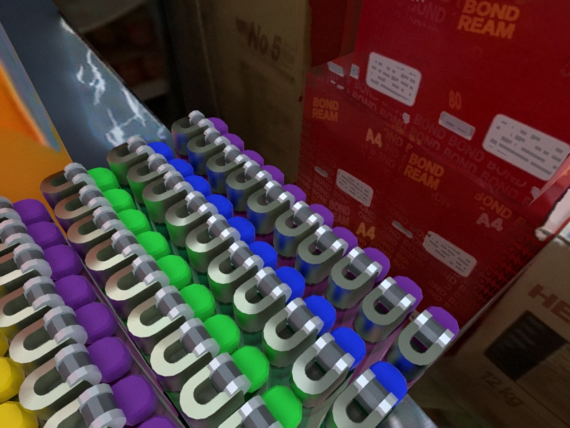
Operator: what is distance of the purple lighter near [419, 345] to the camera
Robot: ~10.3 cm
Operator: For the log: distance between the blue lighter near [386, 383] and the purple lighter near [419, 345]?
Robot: ~1.8 cm
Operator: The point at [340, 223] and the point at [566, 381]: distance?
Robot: ~52.1 cm
